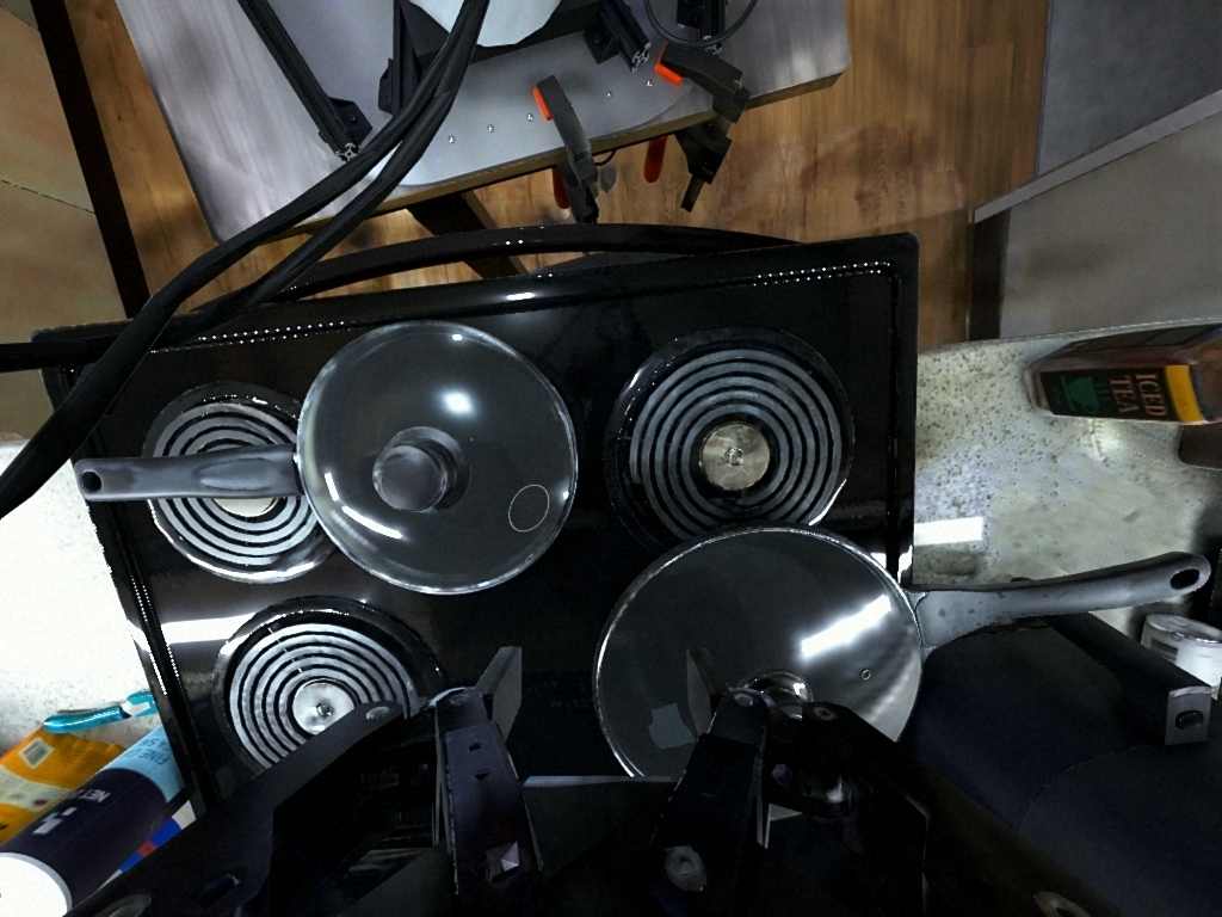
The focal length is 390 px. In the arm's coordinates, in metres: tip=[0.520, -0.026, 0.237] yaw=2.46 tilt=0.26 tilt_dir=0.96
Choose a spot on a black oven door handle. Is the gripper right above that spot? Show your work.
Black oven door handle: at (343, 276)
Going straight down, the gripper lands at: (604, 505)
Error right in the image ≈ -0.262 m
Error up in the image ≈ 0.218 m
Image right, in the arm's axes = (cos(yaw), sin(yaw)) = (cos(2.46), sin(2.46)) = (-0.777, 0.630)
Image up, in the arm's axes = (-sin(yaw), cos(yaw)) = (-0.630, -0.777)
Move = error right · image right + error up · image up = -0.262 · (-0.777, 0.630) + 0.218 · (-0.630, -0.777) = (0.066, -0.334) m
Target = tip + move = (0.520, -0.026) + (0.066, -0.334) = (0.586, -0.360) m
Length of the move = √(0.066² + (-0.334)²) = 0.340 m
Lined up (within 0.02 m)? 0.340 ≥ 0.02, so no
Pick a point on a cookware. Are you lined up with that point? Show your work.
Cookware: at (462, 410)
Going straight down, the gripper lands at: (604, 505)
Error right in the image ≈ -0.091 m
Error up in the image ≈ 0.093 m
Image right, in the arm's axes = (cos(yaw), sin(yaw)) = (cos(2.46), sin(2.46)) = (-0.777, 0.630)
Image up, in the arm's axes = (-sin(yaw), cos(yaw)) = (-0.630, -0.777)
Move = error right · image right + error up · image up = -0.091 · (-0.777, 0.630) + 0.093 · (-0.630, -0.777) = (0.012, -0.130) m
Target = tip + move = (0.520, -0.026) + (0.012, -0.130) = (0.532, -0.156) m
Length of the move = √(0.012² + (-0.130)²) = 0.131 m
Lined up (within 0.02 m)? 0.131 ≥ 0.02, so no
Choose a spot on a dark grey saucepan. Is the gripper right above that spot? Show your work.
Dark grey saucepan: at (245, 473)
Going straight down, the gripper lands at: (604, 505)
Error right in the image ≈ -0.253 m
Error up in the image ≈ 0.048 m
Image right, in the arm's axes = (cos(yaw), sin(yaw)) = (cos(2.46), sin(2.46)) = (-0.777, 0.630)
Image up, in the arm's axes = (-sin(yaw), cos(yaw)) = (-0.630, -0.777)
Move = error right · image right + error up · image up = -0.253 · (-0.777, 0.630) + 0.048 · (-0.630, -0.777) = (0.166, -0.197) m
Target = tip + move = (0.520, -0.026) + (0.166, -0.197) = (0.686, -0.223) m
Length of the move = √(0.166² + (-0.197)²) = 0.258 m
Lined up (within 0.02 m)? 0.258 ≥ 0.02, so no
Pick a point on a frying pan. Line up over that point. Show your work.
Frying pan: at (1047, 596)
Going straight down, the gripper lands at: (604, 505)
Error right in the image ≈ 0.336 m
Error up in the image ≈ -0.046 m
Image right, in the arm's axes = (cos(yaw), sin(yaw)) = (cos(2.46), sin(2.46)) = (-0.777, 0.630)
Image up, in the arm's axes = (-sin(yaw), cos(yaw)) = (-0.630, -0.777)
Move = error right · image right + error up · image up = 0.336 · (-0.777, 0.630) + (-0.046) · (-0.630, -0.777) = (-0.232, 0.247) m
Target = tip + move = (0.520, -0.026) + (-0.232, 0.247) = (0.288, 0.221) m
Length of the move = √((-0.232)² + 0.247²) = 0.339 m
Lined up already (within 0.02 m)? 0.339 ≥ 0.02, so no
